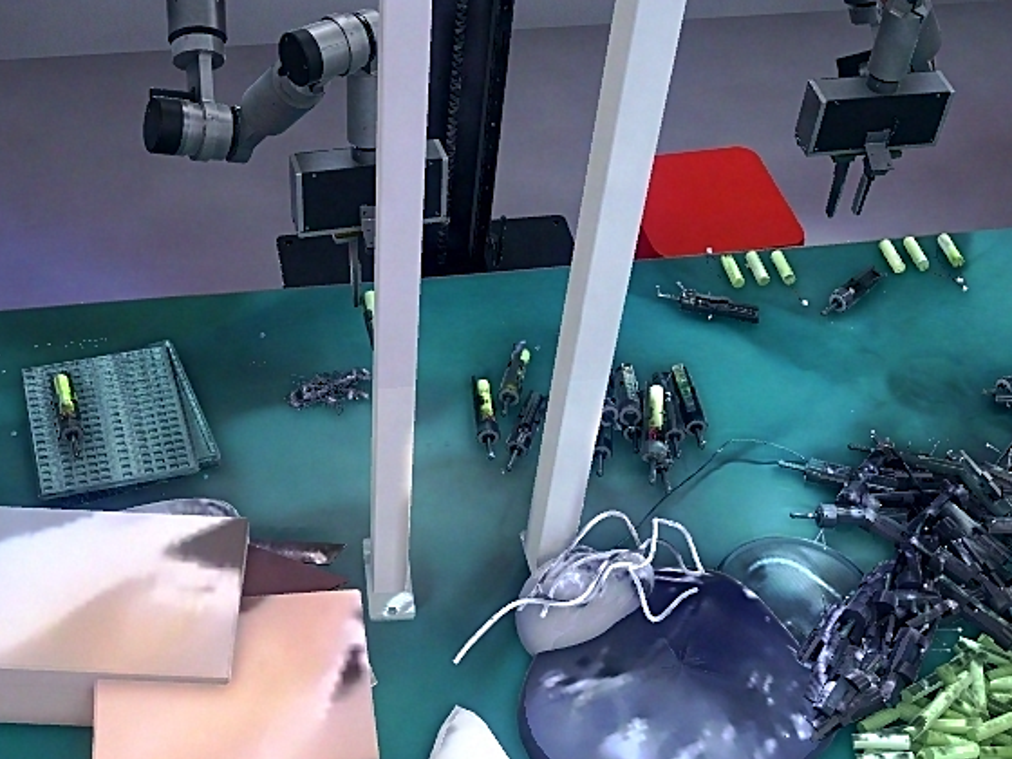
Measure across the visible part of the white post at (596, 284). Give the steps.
Physical size ≈ 5.3 cm
Edges: (569, 279), (626, 290)
Size in the image = sqrt((626 - 569)^2 + (290 - 279)^2) = 58 px
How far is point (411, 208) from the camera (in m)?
1.26
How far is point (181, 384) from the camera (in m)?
1.78
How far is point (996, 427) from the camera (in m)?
1.83
